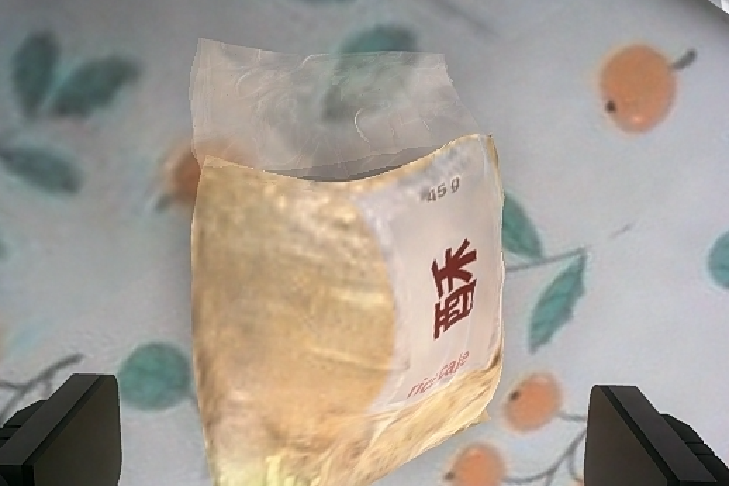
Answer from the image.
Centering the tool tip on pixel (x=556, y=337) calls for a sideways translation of 6 centimeters right.
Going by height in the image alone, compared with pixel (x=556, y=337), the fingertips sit lower.
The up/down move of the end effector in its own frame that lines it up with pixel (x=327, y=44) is 7 centimeters up.
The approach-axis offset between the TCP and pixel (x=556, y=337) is 10 centimeters.
